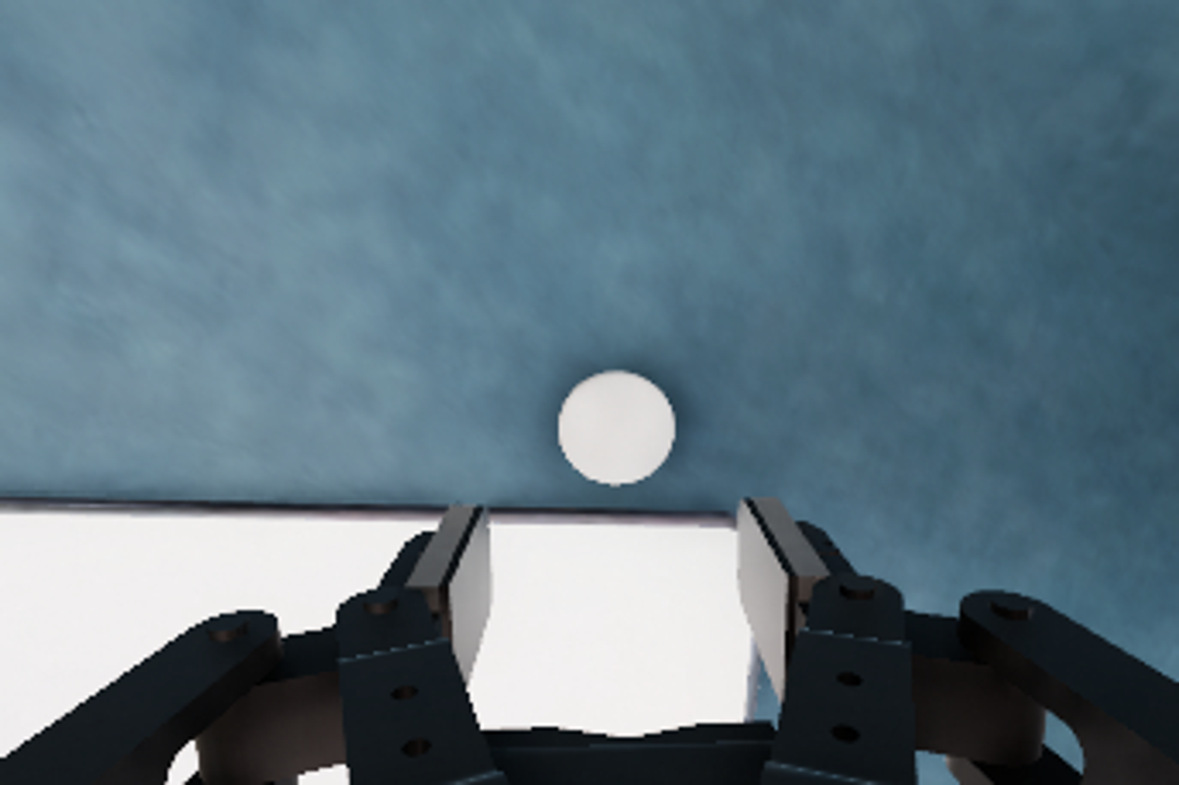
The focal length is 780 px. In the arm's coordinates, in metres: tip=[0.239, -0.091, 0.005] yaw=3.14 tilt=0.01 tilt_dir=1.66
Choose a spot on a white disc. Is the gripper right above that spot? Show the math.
White disc: pixel (628, 440)
Where the gripper would land: (610, 472)
Offset right in the image ≈ 0.005 m
Offset up in the image ≈ 0.009 m
Image right, in the arm's axes = (cos(yaw), sin(yaw)) = (cos(3.14), sin(3.14)) = (-1.000, 0.002)
Image up, in the arm's axes = (-sin(yaw), cos(yaw)) = (-0.002, -1.000)
Move = offset right × image right + offset up × image up = 0.005 × (-1.000, 0.002) + 0.009 × (-0.002, -1.000) = (-0.005, -0.009) m
New position = tip + move = (0.239, -0.091) + (-0.005, -0.009) = (0.234, -0.100) m
Distance to move = √((-0.005)² + (-0.009)²) = 0.010 m
Lined up (within 0.02 m)? 0.010 < 0.02, so yes
